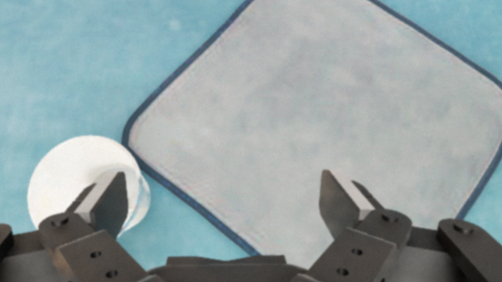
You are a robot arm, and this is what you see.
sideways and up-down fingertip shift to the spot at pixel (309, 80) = 91 millimetres to the right / 19 millimetres up
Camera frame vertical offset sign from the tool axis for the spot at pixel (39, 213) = Down
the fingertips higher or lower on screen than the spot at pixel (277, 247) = Higher
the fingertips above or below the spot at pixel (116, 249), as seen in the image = Above
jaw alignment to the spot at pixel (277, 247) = 51 millimetres to the right / 121 millimetres down
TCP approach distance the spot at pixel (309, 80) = 206 millimetres
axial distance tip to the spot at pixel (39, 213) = 73 millimetres
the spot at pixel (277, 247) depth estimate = 307 millimetres
